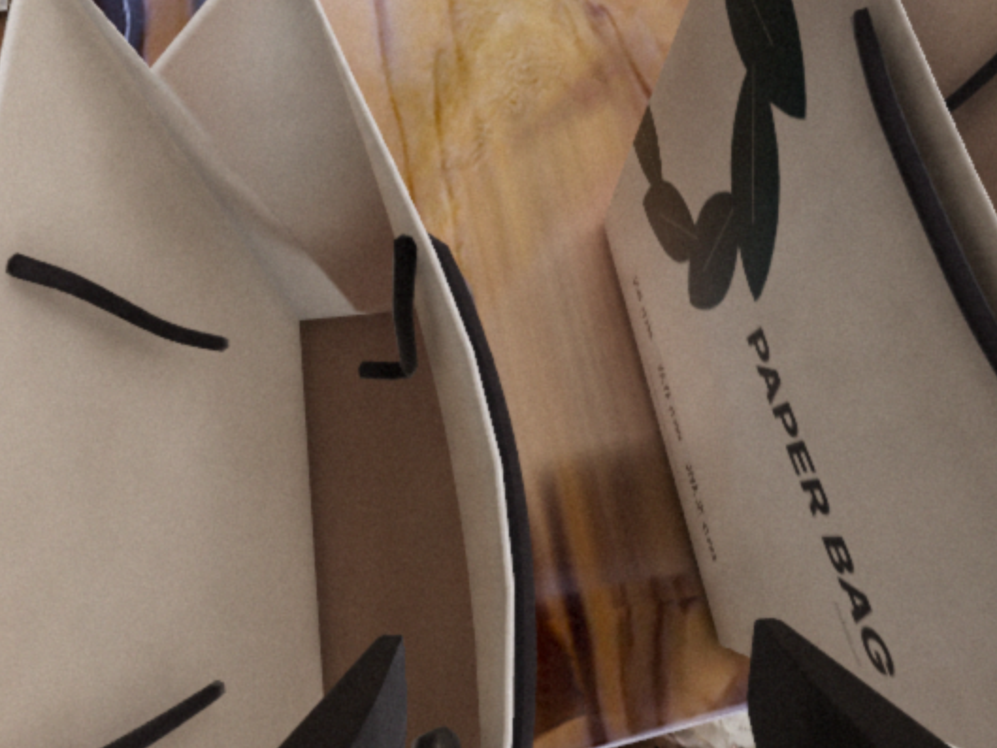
Pixel (210,462) vs pixel (66,117), closer to tool tip?
pixel (66,117)
